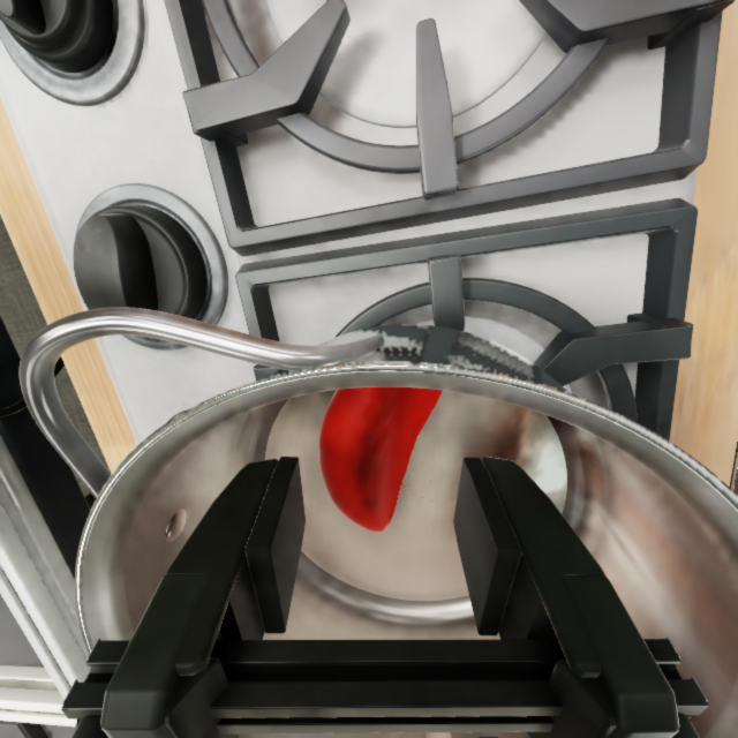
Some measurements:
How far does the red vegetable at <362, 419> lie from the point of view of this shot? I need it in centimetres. approx. 9.7 cm
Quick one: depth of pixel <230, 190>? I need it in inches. approx. 4.5 in
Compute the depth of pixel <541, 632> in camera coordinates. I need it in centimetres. approx. 6.7 cm
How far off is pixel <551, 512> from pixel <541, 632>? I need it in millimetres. approx. 21 mm
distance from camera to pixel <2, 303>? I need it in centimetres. approx. 86.2 cm
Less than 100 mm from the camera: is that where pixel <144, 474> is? yep
